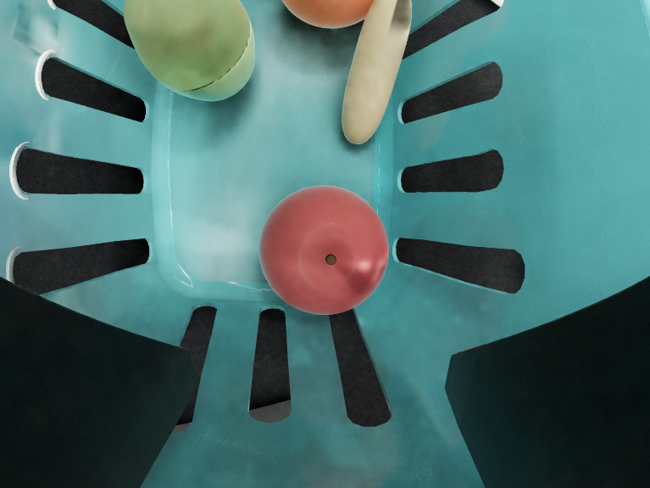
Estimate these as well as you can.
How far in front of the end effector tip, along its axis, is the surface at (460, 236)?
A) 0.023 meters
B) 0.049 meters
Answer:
B) 0.049 meters
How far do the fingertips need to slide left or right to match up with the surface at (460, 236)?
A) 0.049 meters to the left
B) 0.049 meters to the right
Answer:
B) 0.049 meters to the right
